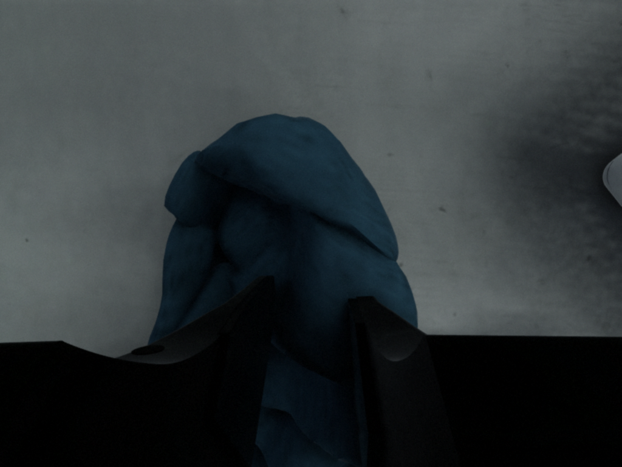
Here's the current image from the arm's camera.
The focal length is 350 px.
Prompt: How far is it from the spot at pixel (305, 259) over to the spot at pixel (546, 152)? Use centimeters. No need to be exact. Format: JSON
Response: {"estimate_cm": 18}

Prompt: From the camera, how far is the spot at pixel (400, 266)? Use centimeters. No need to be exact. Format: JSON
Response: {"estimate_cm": 23}

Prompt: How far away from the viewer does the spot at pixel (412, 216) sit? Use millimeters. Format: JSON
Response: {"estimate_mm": 224}

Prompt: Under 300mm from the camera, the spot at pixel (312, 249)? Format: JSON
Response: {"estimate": true}

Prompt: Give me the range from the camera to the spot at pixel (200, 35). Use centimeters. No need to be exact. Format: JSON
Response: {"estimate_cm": 22}

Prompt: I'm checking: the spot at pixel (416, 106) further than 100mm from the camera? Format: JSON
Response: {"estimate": true}

